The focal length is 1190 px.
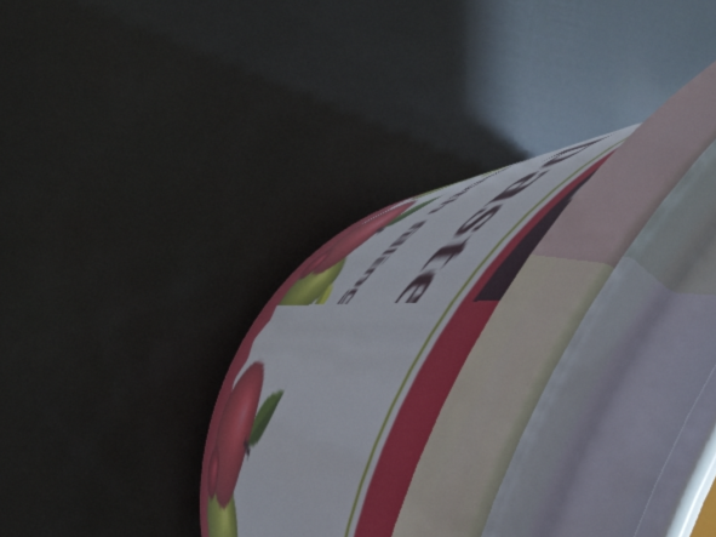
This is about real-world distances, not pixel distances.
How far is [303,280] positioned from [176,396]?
0.040 meters

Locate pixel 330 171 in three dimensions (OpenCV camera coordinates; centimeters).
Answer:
(-0.6, -2.2, 27.5)

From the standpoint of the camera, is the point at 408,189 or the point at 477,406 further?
the point at 408,189

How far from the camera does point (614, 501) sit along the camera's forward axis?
0.097 m

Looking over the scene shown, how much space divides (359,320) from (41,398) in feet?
0.302

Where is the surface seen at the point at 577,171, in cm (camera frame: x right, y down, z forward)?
(3.0, -1.3, 16.5)

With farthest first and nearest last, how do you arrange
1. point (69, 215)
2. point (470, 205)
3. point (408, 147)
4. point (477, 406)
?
point (408, 147) > point (69, 215) > point (470, 205) > point (477, 406)

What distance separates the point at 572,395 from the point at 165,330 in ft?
0.557

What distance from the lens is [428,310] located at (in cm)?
16.5

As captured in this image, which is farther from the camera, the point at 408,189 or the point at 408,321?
the point at 408,189

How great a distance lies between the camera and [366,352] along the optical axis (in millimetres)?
179

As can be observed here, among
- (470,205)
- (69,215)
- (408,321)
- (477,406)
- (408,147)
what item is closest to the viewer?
(477,406)

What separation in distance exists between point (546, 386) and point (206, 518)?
6.46 inches

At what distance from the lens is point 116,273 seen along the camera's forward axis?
0.847 ft

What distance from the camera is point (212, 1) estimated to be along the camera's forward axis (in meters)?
0.265

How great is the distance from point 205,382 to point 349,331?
80 mm

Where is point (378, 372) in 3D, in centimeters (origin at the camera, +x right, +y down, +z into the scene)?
(0.3, 1.5, 16.8)

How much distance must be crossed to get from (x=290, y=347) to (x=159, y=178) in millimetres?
59

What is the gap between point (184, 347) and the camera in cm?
26.4

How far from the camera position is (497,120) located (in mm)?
290

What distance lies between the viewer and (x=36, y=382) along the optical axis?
0.828 feet

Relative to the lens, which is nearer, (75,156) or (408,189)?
(75,156)

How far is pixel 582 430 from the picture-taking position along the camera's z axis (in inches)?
4.09
